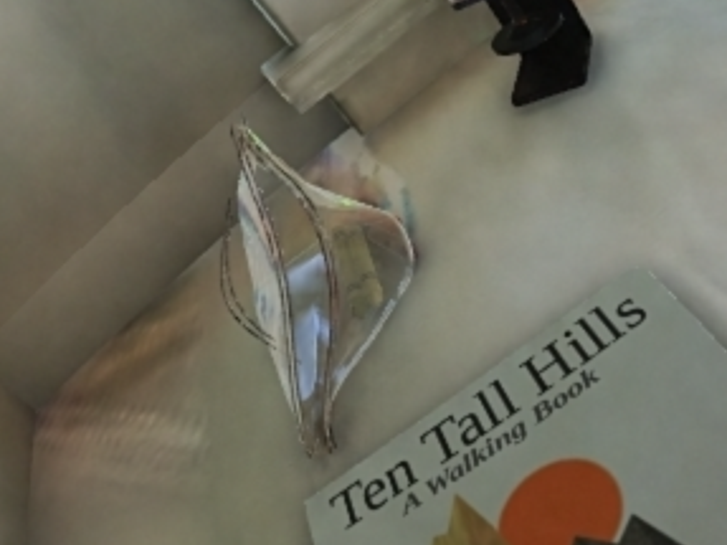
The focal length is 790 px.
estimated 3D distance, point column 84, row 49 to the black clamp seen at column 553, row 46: 11.6 inches.
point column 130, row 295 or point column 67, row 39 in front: Point column 67, row 39.
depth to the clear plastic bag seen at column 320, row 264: 17.6 inches.
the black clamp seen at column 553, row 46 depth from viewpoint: 17.8 inches.
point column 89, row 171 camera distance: 20.4 inches.
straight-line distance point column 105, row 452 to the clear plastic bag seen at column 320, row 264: 7.1 inches.
